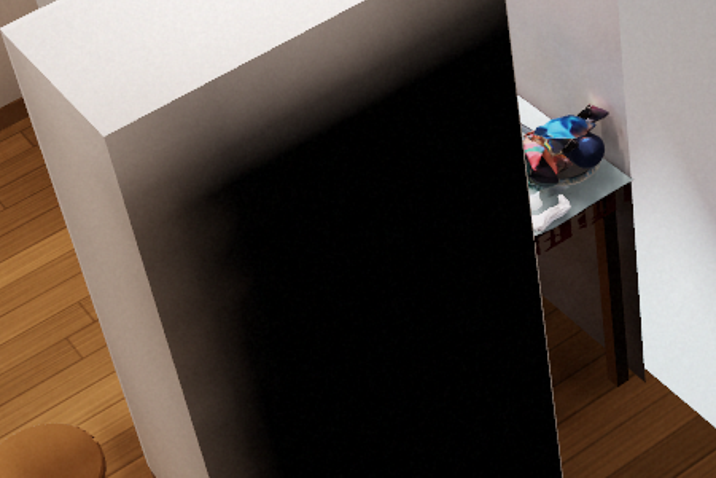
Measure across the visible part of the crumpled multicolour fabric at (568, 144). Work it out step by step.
True size ≈ 12.8 cm
Edge pixels: (555, 117), (578, 165)
Size in the image = √((578 − 555)² + (165 − 117)²) = 53 px
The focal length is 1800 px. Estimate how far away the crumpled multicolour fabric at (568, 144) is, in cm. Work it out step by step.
Depth = focal length × true size ÷ size in the image = 1800 × 12.8 ÷ 53 = 434.7 cm
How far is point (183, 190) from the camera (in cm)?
303.7
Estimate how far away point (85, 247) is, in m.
3.412
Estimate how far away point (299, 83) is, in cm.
307.2
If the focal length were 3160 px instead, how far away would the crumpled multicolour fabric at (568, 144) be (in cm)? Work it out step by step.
Depth = focal length × true size ÷ size in the image = 3160 × 12.8 ÷ 53 = 763.2 cm
